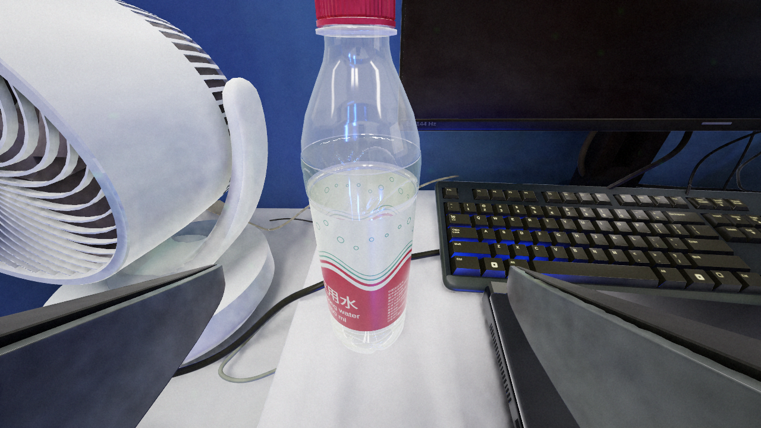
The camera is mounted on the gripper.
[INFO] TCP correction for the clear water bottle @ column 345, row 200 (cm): left: 1.1 and up: 1.7
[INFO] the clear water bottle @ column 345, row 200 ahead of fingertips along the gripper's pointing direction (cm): 4.3
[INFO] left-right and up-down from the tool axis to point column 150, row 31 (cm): left: 16.4 and up: 12.3
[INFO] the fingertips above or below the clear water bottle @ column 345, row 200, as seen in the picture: below
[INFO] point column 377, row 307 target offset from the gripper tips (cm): right: 0.3, down: 5.9 and forward: 7.0
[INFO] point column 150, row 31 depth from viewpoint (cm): 18.2
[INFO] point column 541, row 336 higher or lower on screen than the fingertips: lower
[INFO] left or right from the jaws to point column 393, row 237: right
